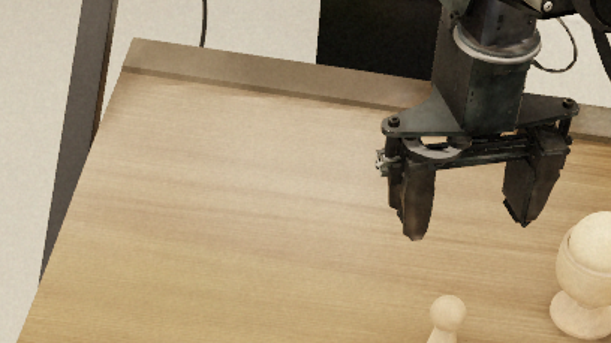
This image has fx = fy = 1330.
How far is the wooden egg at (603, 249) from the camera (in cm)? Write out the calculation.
Actual size ~ 3.6 cm
Endpoints: (603, 211), (603, 272)
Size in pixels = 272 - 211 = 61 px
Depth = focal length * actual size / size in pixels = 1330 * 3.6 / 61 = 78.5 cm
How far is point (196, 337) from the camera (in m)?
0.764
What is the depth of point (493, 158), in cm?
65.4
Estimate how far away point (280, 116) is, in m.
0.911
